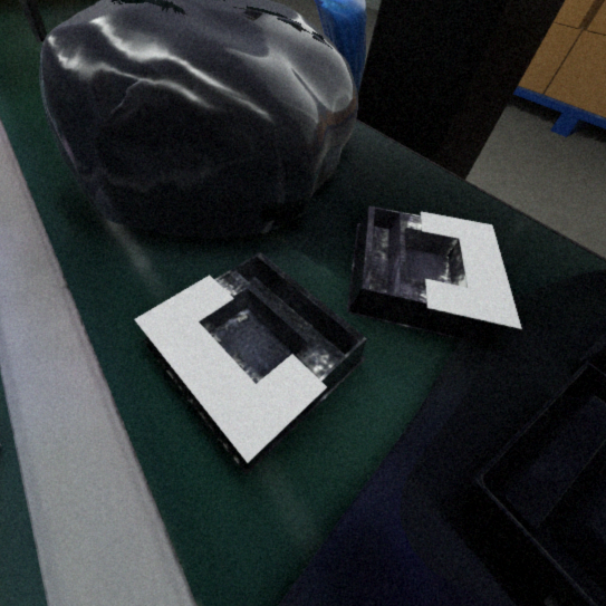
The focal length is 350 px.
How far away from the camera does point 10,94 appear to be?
1.106ft

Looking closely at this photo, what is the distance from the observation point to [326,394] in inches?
7.29

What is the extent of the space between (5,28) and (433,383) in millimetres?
767

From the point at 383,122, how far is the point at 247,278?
356mm

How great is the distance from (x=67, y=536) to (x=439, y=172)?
0.36m

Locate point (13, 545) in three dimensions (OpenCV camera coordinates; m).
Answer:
(-0.111, 0.092, 0.128)

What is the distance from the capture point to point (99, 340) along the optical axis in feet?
0.59

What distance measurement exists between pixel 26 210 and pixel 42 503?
202mm

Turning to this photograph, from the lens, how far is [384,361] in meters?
0.20

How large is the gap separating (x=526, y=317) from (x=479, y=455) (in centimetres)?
9.9

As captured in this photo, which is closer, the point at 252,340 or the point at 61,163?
the point at 252,340

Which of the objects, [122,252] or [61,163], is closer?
[122,252]

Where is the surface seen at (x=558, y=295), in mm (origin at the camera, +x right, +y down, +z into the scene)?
(154, -7, 245)

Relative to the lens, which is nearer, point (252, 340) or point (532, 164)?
point (252, 340)

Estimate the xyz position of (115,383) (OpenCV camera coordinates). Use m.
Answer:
(-0.096, 0.040, 0.170)

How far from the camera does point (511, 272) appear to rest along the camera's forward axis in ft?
0.86

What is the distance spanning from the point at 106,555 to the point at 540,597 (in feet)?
0.52

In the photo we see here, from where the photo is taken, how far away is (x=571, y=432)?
6.58 inches

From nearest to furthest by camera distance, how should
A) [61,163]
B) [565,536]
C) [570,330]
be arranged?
[565,536], [570,330], [61,163]

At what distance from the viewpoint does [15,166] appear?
0.26 meters

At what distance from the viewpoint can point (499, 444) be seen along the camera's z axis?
7.26 inches

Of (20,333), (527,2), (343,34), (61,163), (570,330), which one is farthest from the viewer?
(343,34)

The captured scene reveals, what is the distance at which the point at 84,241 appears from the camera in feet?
0.73
